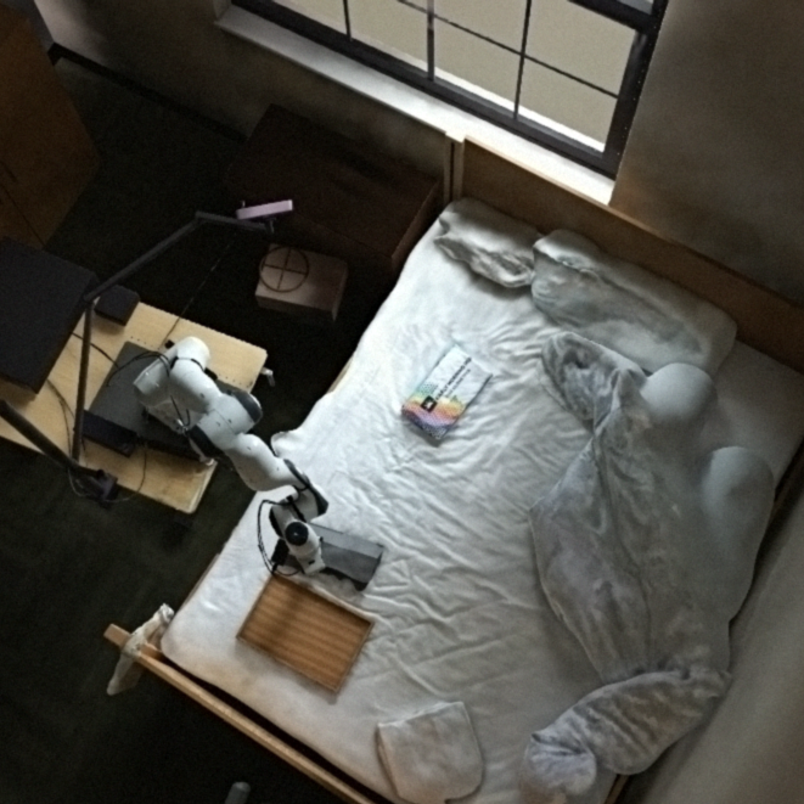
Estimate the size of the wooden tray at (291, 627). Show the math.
Physical size ~ 34.9 cm
Edge pixels: (257, 604), (353, 656)
Size in the image = sqrt((353 - 257)**2 + (656 - 604)**2) = 109 px
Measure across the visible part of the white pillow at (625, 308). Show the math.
Physical size ~ 69.1 cm
Edge pixels: (534, 262), (723, 359)
Size in the image = sqrt((723 - 534)**2 + (359 - 262)**2) = 212 px
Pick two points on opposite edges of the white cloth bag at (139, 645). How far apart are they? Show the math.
Physical size ~ 31.0 cm
Edge pixels: (114, 694), (160, 606)
Size in the image = sqrt((160 - 114)**2 + (694 - 606)**2) = 99 px
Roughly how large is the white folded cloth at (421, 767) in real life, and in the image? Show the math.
Physical size ~ 28.3 cm
Edge pixels: (391, 779), (477, 746)
Size in the image = sqrt((477 - 391)**2 + (779 - 746)**2) = 92 px
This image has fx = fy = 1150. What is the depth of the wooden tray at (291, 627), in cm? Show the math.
Distance = focal length * physical size / size in the image = 1150 * 34.9 / 109 = 368.2 cm
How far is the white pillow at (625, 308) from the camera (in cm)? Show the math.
Distance = focal length * physical size / size in the image = 1150 * 69.1 / 212 = 374.8 cm
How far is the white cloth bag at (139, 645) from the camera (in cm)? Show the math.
Distance = focal length * physical size / size in the image = 1150 * 31.0 / 99 = 360.1 cm
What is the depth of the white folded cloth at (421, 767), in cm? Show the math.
Distance = focal length * physical size / size in the image = 1150 * 28.3 / 92 = 353.8 cm
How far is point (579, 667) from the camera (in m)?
3.556
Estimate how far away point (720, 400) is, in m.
3.757
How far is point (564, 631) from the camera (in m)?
3.586
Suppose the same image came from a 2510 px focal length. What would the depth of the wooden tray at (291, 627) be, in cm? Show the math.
Distance = focal length * physical size / size in the image = 2510 * 34.9 / 109 = 803.7 cm
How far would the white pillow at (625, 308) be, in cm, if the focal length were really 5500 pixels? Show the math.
Distance = focal length * physical size / size in the image = 5500 * 69.1 / 212 = 1792.7 cm
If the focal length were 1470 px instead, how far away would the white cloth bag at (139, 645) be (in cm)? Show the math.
Distance = focal length * physical size / size in the image = 1470 * 31.0 / 99 = 460.3 cm
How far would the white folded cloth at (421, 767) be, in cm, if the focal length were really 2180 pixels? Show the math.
Distance = focal length * physical size / size in the image = 2180 * 28.3 / 92 = 670.6 cm
